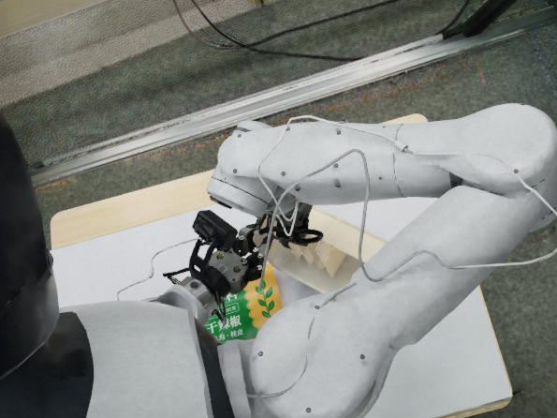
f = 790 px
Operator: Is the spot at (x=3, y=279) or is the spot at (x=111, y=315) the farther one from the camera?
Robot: I'd go with the spot at (x=111, y=315).
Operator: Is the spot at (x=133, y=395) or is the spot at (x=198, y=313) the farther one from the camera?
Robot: The spot at (x=198, y=313), I'd say.
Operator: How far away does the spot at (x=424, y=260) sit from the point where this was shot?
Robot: Close to 736 millimetres.
